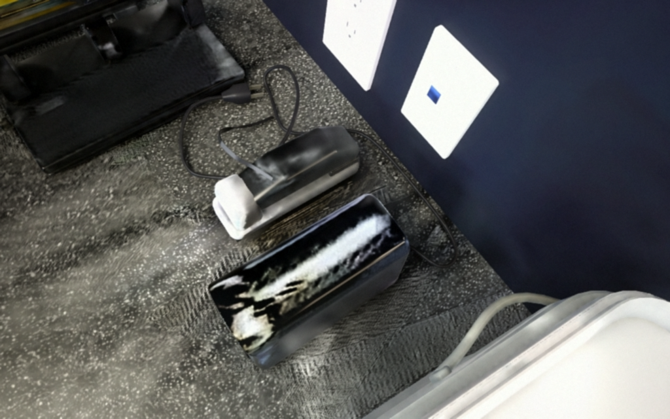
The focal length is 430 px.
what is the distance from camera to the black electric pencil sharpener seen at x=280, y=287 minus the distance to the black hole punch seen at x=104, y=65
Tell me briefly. Approximately -16 cm.
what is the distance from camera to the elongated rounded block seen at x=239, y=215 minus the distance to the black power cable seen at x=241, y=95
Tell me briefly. Approximately -10 cm.
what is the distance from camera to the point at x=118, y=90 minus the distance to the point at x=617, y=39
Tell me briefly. Approximately 25 cm.
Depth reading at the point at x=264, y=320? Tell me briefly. 33 cm from the camera.
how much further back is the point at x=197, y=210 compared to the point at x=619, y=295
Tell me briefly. By about 26 cm.
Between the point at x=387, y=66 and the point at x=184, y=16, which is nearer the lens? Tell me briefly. The point at x=387, y=66 sits closer.
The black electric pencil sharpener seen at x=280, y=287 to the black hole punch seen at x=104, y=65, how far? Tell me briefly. ~36 cm
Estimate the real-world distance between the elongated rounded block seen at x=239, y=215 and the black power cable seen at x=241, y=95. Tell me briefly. About 18 cm apart.
